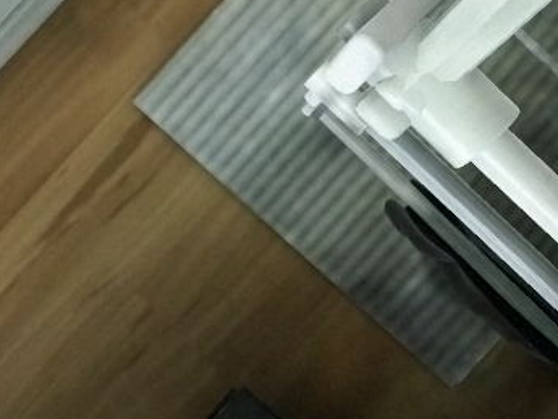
| closer to viewer the dark cloth at (413, 227) vs the point at (335, 219) | dark cloth at (413, 227) |
| camera-to-white drying rack at (458, 101) distance (m) | 0.29 |
| the dark cloth at (413, 227) distance from the white drying rack at (458, 101) (m) | 0.75 |
